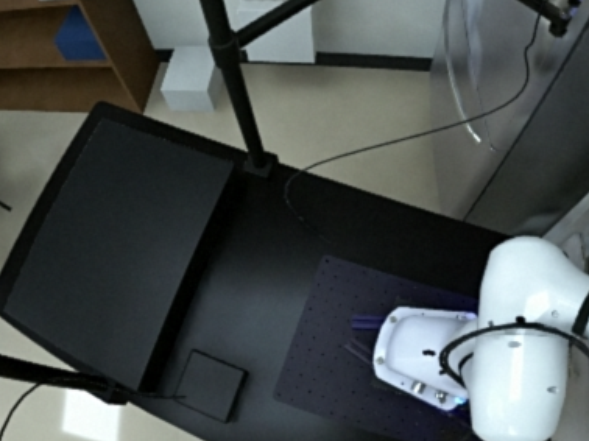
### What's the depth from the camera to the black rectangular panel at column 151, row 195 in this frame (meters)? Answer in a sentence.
From where the picture was taken, the black rectangular panel at column 151, row 195 is about 0.942m away.

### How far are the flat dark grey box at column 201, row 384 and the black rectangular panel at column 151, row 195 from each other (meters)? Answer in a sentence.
distance from the flat dark grey box at column 201, row 384 to the black rectangular panel at column 151, row 195 is roughly 0.378m

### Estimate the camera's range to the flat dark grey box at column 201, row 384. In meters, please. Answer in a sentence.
Seen from the camera, the flat dark grey box at column 201, row 384 lies at a depth of 0.860m.

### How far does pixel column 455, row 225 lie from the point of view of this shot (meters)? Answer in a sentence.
Seen from the camera, pixel column 455, row 225 lies at a depth of 0.956m.

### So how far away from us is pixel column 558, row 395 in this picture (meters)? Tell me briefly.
The depth at pixel column 558, row 395 is 0.433m.

